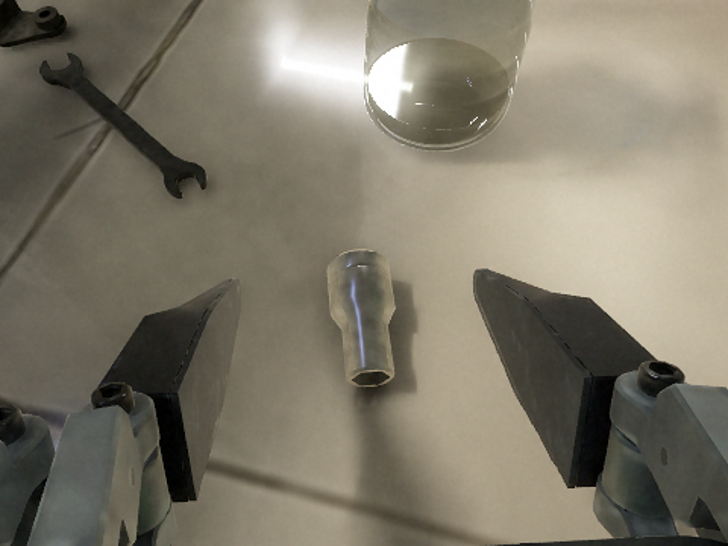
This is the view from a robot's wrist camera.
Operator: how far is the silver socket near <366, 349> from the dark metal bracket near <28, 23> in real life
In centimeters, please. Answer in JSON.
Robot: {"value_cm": 25.5}
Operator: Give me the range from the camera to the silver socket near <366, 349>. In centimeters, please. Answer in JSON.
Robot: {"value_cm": 16.5}
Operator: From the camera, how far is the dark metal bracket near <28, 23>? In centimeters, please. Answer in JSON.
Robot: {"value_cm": 27.4}
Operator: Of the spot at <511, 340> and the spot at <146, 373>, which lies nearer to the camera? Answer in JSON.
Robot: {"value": "spot at <146, 373>"}
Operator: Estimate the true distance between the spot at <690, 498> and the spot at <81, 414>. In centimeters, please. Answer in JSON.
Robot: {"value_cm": 6.5}
